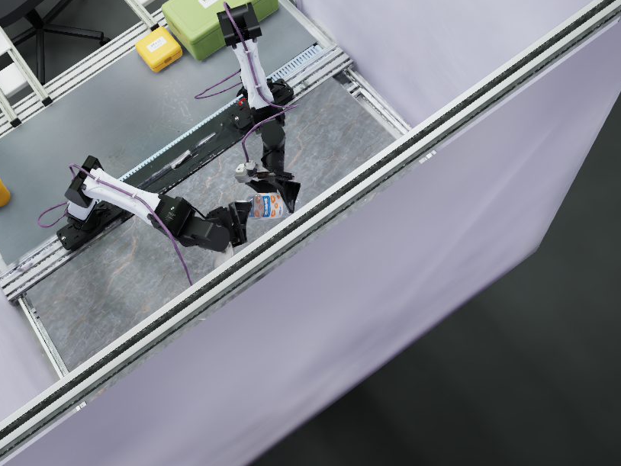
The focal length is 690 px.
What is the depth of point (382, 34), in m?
1.82
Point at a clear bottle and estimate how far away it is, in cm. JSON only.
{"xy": [270, 204], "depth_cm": 173.0}
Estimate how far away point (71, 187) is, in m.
1.55
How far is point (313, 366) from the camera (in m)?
1.34
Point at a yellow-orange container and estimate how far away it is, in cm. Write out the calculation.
Location: (156, 41)
Opposite edges: (143, 59), (174, 38)
Apparent span = sqrt((174 - 143)^2 + (59 - 38)^2) = 37 px
Real span: about 11.7 cm
Depth = focal length * real span / apparent span = 690 * 11.7 / 37 = 218.2 cm
